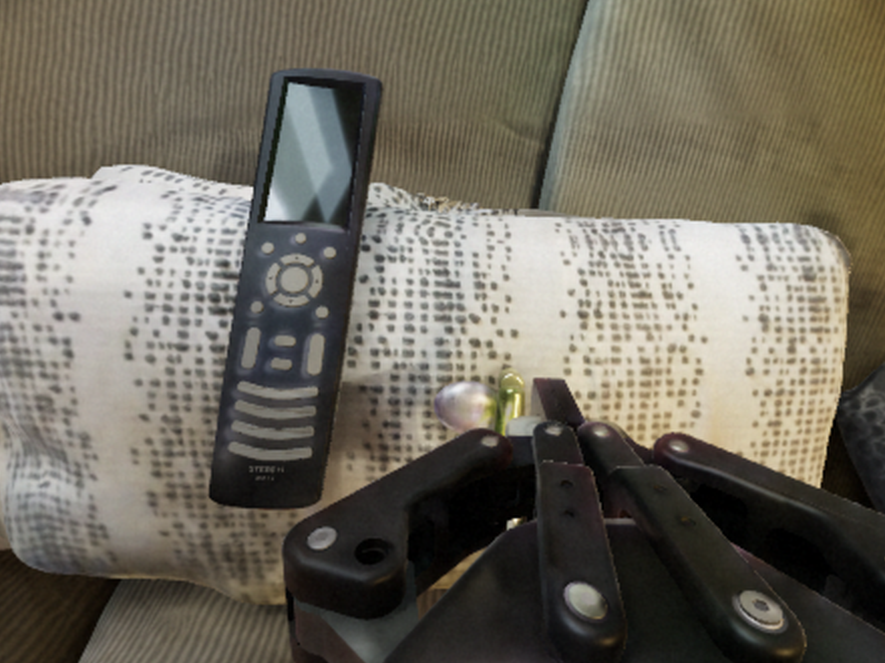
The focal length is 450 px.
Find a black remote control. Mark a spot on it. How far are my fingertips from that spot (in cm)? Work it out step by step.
Where the fingertips would meet: pixel (548, 403), depth: about 16.6 cm
Black remote control: pixel (312, 127), depth: about 24.5 cm
Forward = object depth - fingertip depth = 24.5 - 16.6 = 7.9 cm
Right of the fingertips: about -11.4 cm
Down from the fingertips: about -13.5 cm
Distance = sqrt(forward^2 + right^2 + down^2) = sqrt(7.9^2 + (-11.4)^2 + (-13.5)^2) = 19.4 cm
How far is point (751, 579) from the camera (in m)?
0.070
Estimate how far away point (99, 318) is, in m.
0.240
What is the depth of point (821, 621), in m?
0.070
